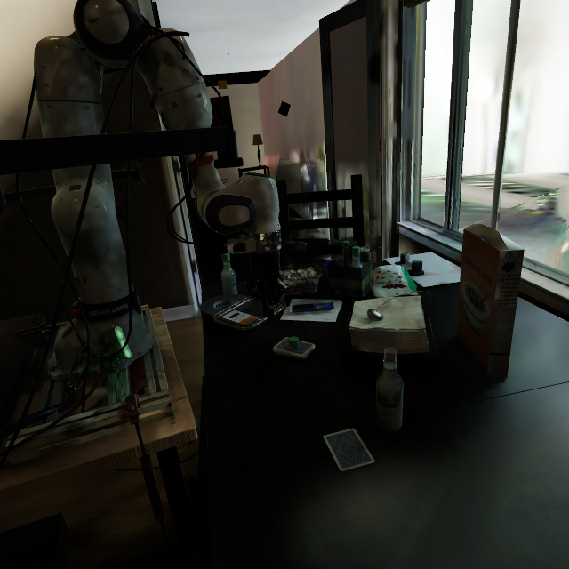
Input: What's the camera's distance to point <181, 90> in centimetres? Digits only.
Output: 78.0
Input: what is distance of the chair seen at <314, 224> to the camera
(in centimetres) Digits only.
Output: 198.0
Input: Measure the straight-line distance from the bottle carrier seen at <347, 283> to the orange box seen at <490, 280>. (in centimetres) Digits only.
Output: 52.6
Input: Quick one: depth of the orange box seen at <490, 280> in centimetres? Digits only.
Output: 83.7
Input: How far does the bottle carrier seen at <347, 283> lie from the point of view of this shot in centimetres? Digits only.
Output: 131.5
